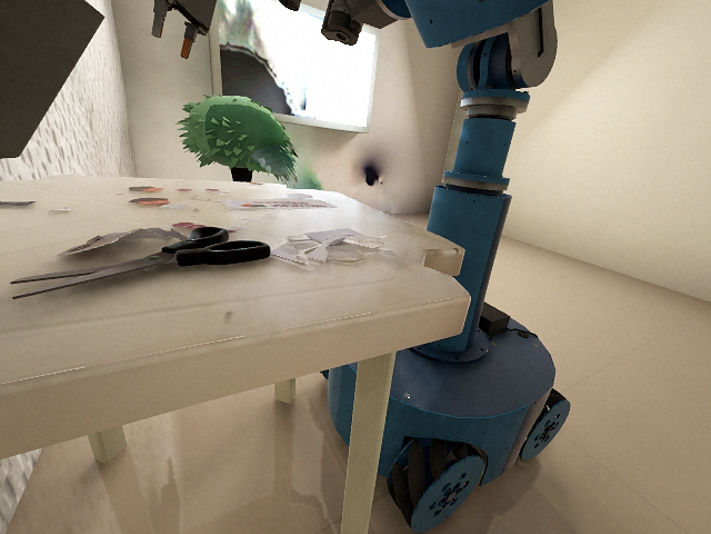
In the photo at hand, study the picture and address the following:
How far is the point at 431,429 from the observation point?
21.57 inches

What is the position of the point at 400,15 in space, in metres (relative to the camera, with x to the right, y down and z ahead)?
(0.092, -0.517, 0.598)

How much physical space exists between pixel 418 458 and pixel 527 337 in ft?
1.54

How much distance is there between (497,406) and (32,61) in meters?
0.70

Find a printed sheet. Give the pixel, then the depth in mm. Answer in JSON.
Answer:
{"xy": [323, 205], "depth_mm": 507}

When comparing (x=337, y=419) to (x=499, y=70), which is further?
(x=337, y=419)

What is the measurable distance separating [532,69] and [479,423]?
0.64 meters

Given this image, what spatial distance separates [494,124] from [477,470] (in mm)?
676

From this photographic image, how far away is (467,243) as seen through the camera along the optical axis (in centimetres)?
60.5

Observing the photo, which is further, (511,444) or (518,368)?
(518,368)

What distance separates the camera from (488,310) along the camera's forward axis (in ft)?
2.76

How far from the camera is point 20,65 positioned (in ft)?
0.38

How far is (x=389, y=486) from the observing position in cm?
58.3

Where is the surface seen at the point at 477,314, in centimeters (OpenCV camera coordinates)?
(28.4, 11.0, 68.1)

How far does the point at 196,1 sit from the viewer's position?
0.61 m

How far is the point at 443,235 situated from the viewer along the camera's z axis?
2.048 feet

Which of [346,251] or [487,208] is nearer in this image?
[346,251]

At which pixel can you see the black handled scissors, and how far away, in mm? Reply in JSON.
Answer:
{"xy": [200, 240], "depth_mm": 247}

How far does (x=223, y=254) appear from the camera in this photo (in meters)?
0.23
